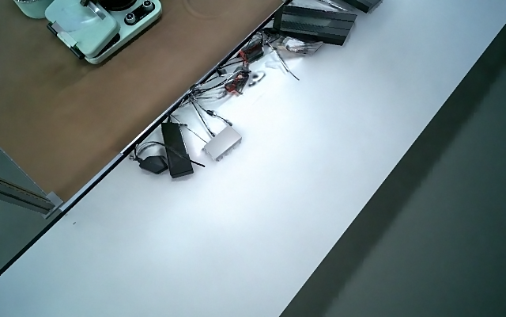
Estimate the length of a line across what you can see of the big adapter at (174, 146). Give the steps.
Real size ≈ 19.5 cm
Endpoints: (168, 122), (182, 175)
Size in pixels = √((182 − 168)² + (175 − 122)²) = 55 px
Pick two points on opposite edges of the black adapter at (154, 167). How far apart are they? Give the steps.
Real size ≈ 7.0 cm
Endpoints: (146, 157), (159, 173)
Size in pixels = √((159 − 146)² + (173 − 157)²) = 21 px
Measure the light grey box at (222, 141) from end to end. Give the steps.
Real size ≈ 12.8 cm
Endpoints: (208, 154), (235, 131)
Size in pixels = √((235 − 208)² + (154 − 131)²) = 35 px
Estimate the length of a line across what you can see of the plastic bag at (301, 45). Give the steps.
Real size ≈ 14.6 cm
Endpoints: (282, 43), (318, 48)
Size in pixels = √((318 − 282)² + (48 − 43)²) = 36 px
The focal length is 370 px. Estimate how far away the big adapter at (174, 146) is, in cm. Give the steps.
Depth = focal length × real size / size in pixels = 370 × 19.5 / 55 = 131.2 cm
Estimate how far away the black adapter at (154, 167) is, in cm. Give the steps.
Depth = focal length × real size / size in pixels = 370 × 7.0 / 21 = 123.3 cm
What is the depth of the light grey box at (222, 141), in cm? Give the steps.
Depth = focal length × real size / size in pixels = 370 × 12.8 / 35 = 135.3 cm
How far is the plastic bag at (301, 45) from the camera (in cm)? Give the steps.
Depth = focal length × real size / size in pixels = 370 × 14.6 / 36 = 150.1 cm
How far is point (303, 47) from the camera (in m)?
1.457
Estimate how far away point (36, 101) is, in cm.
131.6
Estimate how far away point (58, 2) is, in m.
1.322
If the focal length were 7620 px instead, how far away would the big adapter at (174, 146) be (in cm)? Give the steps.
Depth = focal length × real size / size in pixels = 7620 × 19.5 / 55 = 2701.6 cm
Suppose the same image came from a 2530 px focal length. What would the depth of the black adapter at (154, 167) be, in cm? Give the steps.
Depth = focal length × real size / size in pixels = 2530 × 7.0 / 21 = 843.3 cm
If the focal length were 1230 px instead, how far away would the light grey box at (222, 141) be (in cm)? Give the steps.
Depth = focal length × real size / size in pixels = 1230 × 12.8 / 35 = 449.8 cm
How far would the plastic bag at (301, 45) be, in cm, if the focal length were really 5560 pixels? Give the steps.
Depth = focal length × real size / size in pixels = 5560 × 14.6 / 36 = 2254.9 cm
